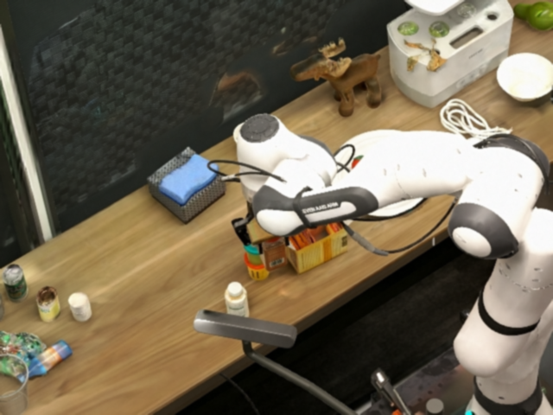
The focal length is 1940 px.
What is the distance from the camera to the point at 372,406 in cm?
372.8

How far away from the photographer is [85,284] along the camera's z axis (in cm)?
380.4

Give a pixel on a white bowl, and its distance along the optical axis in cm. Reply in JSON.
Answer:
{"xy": [531, 80], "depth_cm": 404.1}

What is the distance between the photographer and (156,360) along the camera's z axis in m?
3.689

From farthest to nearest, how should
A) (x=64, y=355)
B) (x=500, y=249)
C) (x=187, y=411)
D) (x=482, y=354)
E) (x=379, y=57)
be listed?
1. (x=187, y=411)
2. (x=379, y=57)
3. (x=64, y=355)
4. (x=482, y=354)
5. (x=500, y=249)

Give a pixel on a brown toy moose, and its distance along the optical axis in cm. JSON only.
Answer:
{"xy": [337, 72], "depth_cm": 390.7}

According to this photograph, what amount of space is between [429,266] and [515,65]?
1.093m

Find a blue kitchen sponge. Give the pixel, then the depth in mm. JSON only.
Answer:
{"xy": [181, 188], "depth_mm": 3825}

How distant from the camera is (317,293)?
12.337 ft

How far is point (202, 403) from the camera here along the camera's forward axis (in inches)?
188.56

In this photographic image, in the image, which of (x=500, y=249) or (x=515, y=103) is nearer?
(x=500, y=249)

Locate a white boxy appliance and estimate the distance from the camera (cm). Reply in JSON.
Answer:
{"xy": [463, 24], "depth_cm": 396.2}

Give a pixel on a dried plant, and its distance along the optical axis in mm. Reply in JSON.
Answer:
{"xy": [435, 64], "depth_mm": 3897}

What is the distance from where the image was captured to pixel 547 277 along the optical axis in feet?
10.375

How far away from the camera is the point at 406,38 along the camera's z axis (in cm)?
394.7

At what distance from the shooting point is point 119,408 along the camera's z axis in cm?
362.9

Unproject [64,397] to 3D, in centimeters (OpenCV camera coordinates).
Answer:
(-39.9, 35.7, 365.1)

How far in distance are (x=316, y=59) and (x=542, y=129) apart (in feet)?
1.603

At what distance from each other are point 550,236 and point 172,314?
91.8 centimetres

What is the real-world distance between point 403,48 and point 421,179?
864 mm

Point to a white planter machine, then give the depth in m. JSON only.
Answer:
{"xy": [429, 94], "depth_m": 3.979}

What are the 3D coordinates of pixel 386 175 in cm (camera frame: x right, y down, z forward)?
(17.9, -5.1, 315.6)

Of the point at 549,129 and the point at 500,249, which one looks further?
the point at 549,129
